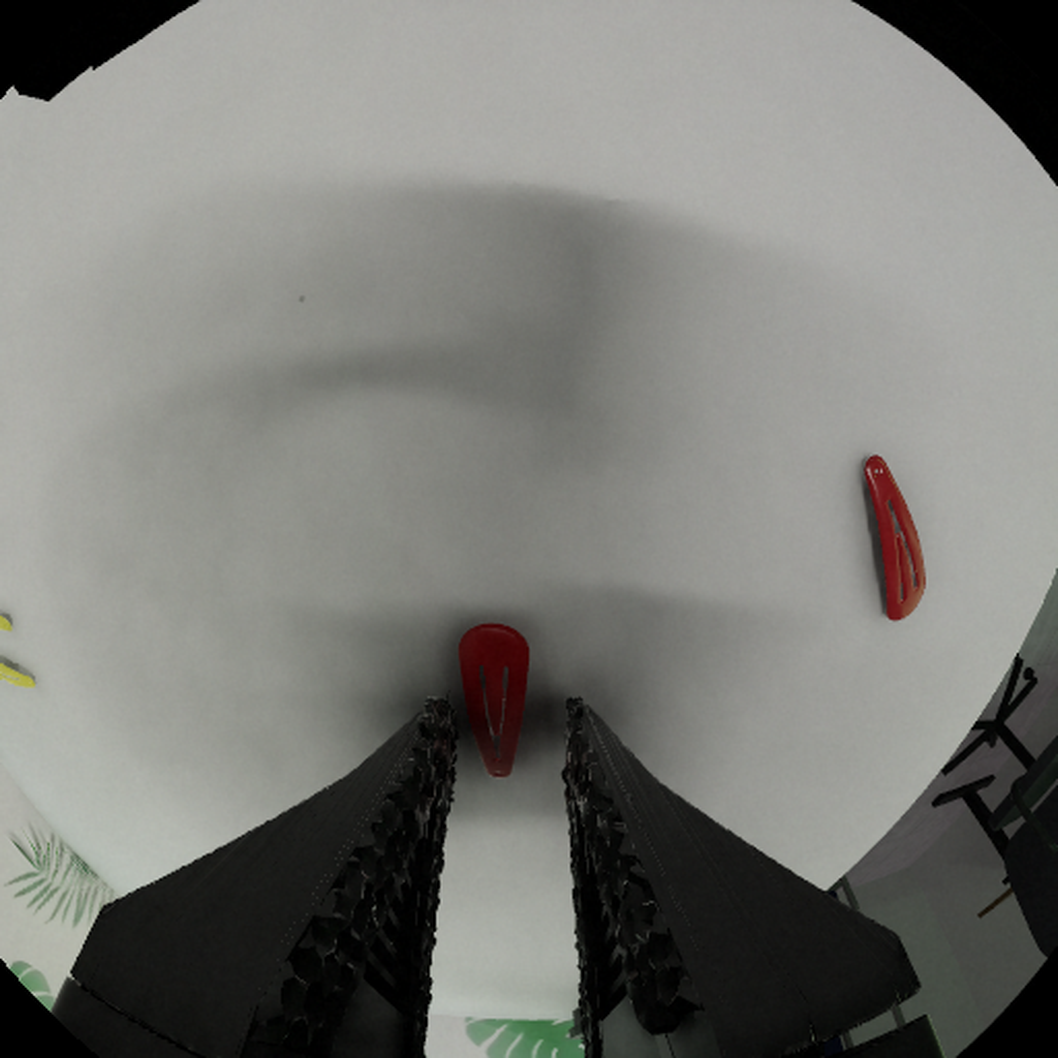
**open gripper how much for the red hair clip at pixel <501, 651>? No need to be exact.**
roughly 1 centimeter

